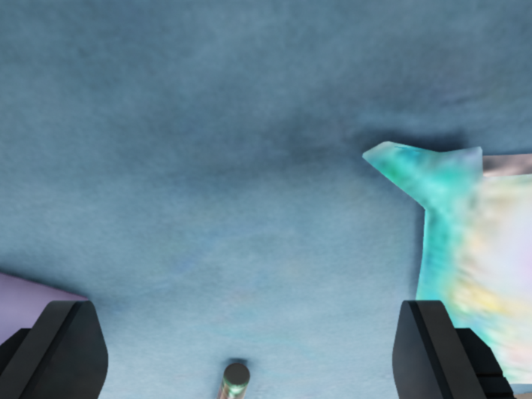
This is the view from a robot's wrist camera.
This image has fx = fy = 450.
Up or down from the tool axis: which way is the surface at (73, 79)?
up
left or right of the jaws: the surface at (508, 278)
right
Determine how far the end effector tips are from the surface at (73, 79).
around 7.6 cm
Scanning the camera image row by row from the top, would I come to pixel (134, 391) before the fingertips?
no
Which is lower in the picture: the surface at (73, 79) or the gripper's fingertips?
the gripper's fingertips
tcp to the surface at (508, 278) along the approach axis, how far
around 4.1 cm
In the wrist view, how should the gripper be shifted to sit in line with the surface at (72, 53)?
4.3 cm left; 4.7 cm up
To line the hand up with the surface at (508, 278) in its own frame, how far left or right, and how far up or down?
7.7 cm right; 1.9 cm down
